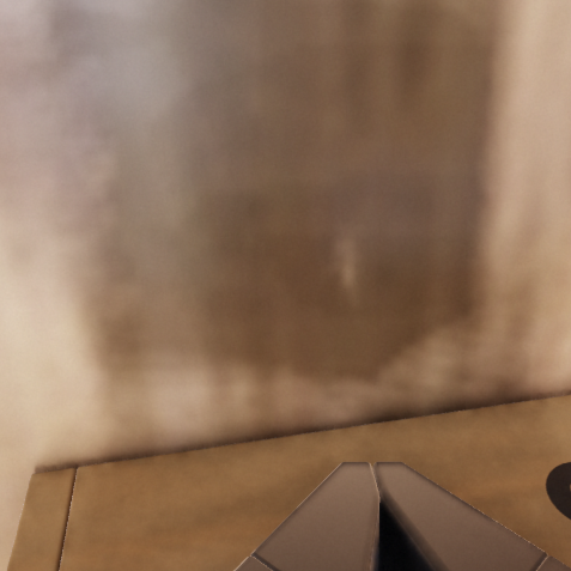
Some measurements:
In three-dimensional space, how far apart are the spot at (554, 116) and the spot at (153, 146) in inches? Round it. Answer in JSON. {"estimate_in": 2}
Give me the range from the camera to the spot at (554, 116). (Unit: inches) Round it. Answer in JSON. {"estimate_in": 4}
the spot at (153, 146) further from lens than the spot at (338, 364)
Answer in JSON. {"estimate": false}
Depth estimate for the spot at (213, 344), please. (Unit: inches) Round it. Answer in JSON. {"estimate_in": 4}
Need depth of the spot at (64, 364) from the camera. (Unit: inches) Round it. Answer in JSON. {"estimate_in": 4}
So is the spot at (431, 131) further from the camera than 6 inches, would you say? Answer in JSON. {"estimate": false}
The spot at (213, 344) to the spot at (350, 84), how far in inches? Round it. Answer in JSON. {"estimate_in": 2}
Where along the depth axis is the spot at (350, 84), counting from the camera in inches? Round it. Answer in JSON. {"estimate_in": 4}
